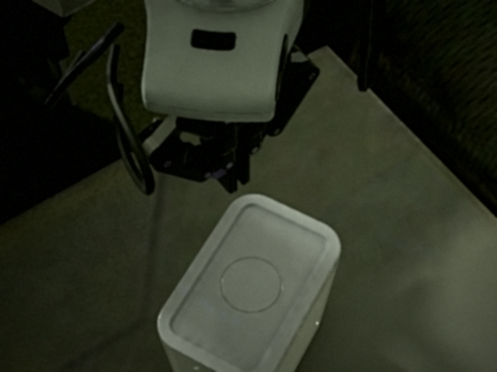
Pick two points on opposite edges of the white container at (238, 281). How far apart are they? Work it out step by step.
True size ≈ 10.5 cm
Opposite edges: (195, 257), (305, 318)
Size in the image = √((305 - 195)² + (318 - 257)²) = 126 px
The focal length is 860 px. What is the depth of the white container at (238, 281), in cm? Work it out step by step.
Distance = focal length · true size / size in the image = 860 · 10.5 / 126 = 71.7 cm
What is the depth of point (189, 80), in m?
0.40
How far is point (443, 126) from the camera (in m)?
1.07
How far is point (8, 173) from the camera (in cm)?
122.3
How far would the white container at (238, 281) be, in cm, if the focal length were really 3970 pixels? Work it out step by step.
Distance = focal length · true size / size in the image = 3970 · 10.5 / 126 = 330.8 cm
